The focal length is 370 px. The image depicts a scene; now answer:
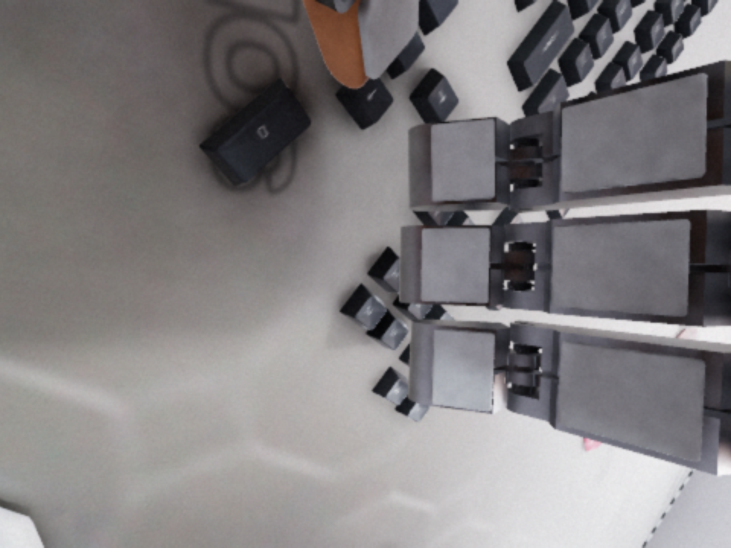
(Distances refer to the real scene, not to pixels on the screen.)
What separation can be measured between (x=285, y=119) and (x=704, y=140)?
4.62 inches

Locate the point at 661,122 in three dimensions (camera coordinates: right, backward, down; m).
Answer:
(0.079, -0.102, -0.041)

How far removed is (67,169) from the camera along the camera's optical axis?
10.1cm

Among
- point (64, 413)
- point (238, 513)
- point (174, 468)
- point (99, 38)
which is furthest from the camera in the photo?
point (238, 513)

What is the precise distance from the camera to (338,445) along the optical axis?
200 mm

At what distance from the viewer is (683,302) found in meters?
0.102

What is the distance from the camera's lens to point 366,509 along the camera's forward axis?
234 millimetres

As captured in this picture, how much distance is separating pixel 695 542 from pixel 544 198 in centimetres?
116.8

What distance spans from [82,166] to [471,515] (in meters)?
0.367

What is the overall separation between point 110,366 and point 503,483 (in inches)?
13.31

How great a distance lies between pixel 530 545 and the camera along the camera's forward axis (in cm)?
43.6

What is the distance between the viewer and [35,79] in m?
0.092

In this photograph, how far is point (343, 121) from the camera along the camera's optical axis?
5.61 inches

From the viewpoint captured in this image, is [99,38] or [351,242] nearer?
[99,38]

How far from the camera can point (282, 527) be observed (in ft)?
0.645

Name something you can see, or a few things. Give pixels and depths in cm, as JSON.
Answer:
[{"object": "zero keycap", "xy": [239, 137], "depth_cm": 11.7}]

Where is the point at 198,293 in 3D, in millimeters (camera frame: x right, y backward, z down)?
(-62, -132, 7)

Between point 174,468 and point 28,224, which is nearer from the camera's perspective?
point 28,224
